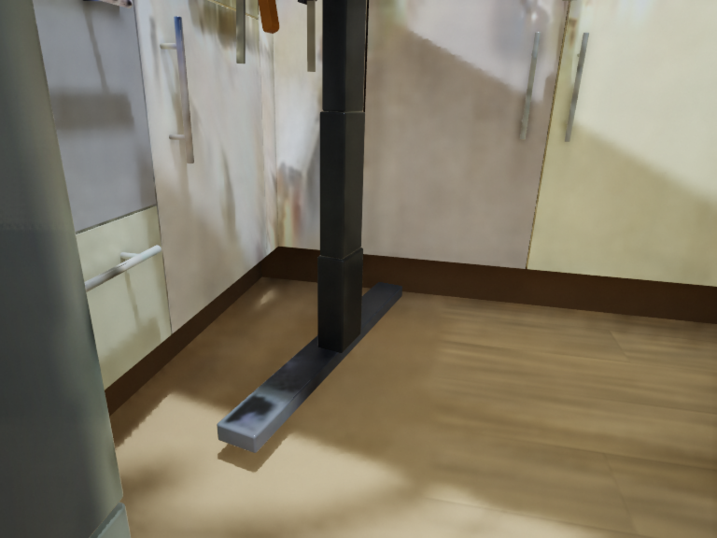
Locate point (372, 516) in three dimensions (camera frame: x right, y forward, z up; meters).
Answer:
(0.017, 0.613, -0.319)

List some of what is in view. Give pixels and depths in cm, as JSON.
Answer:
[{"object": "cream cabinet door", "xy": [194, 54], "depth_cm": 77.5}]

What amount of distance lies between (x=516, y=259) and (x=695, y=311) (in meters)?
0.482

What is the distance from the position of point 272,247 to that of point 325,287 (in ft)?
1.356

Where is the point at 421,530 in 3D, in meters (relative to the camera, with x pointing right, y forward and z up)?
(0.079, 0.597, -0.327)

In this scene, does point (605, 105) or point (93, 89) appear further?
point (605, 105)

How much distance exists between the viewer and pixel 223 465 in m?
0.689

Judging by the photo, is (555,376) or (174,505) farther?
(555,376)

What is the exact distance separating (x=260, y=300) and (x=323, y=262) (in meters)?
0.463

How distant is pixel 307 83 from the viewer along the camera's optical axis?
110.6cm

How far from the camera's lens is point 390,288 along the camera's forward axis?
1181mm

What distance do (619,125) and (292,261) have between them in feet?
2.848

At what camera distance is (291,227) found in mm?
1233

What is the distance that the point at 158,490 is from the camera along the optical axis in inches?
25.27

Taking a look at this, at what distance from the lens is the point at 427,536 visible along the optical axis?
589mm

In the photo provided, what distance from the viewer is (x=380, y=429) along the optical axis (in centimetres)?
77.5

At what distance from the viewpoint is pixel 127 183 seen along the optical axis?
2.111ft

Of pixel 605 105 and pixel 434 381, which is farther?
pixel 605 105
